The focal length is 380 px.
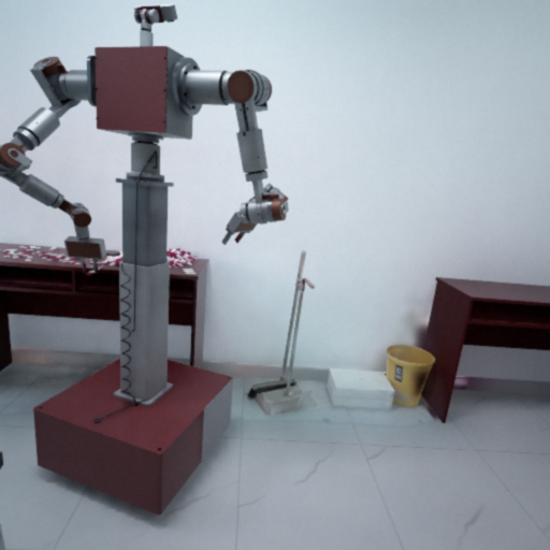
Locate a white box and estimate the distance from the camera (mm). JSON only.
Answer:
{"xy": [365, 400], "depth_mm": 2186}

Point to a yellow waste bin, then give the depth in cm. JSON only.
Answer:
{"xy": [406, 370], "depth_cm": 218.4}

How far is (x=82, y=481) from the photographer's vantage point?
143.4 cm

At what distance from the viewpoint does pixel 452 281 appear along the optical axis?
2244mm

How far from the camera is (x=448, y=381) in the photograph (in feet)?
6.913

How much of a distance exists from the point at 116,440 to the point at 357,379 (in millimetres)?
1411

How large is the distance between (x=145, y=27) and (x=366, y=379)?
80.03 inches

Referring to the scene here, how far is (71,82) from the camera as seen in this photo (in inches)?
53.80

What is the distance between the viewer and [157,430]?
1391mm

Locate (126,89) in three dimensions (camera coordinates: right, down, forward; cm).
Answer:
(-49.6, -61.8, 126.3)

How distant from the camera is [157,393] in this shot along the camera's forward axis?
1592mm

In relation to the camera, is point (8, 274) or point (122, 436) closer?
point (122, 436)

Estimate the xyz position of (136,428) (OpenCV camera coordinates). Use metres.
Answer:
(-0.507, 0.562, 1.392)

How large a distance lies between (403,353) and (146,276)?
1712 millimetres

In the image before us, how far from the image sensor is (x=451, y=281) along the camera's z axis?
2.241 metres

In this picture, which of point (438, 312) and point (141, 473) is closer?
point (141, 473)

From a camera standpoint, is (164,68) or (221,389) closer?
(164,68)

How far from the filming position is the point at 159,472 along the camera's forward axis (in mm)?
1292

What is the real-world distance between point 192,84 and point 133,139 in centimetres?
29.7
